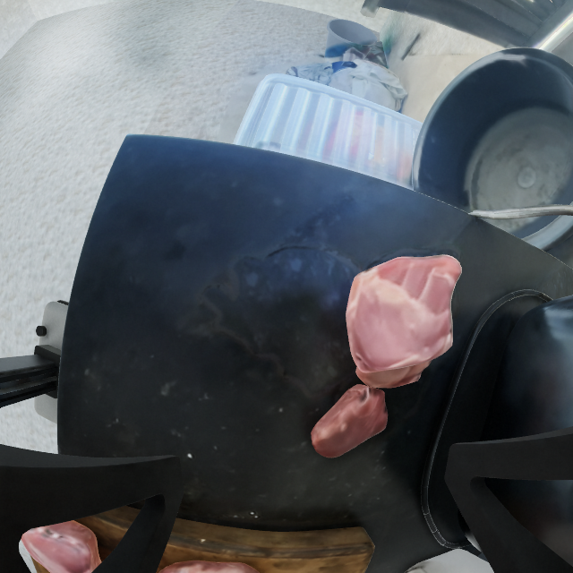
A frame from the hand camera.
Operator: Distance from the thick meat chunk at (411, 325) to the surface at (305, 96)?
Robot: 0.645 m
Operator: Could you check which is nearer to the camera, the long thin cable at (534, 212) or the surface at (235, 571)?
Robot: the surface at (235, 571)
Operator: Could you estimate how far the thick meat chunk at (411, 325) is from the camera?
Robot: 0.131 m
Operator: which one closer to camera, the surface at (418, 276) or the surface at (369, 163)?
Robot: the surface at (418, 276)
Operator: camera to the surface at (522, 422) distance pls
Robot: 0.139 m
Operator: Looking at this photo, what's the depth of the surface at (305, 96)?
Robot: 0.564 m
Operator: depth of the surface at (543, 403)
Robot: 0.126 m
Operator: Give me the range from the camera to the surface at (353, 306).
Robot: 0.154 m
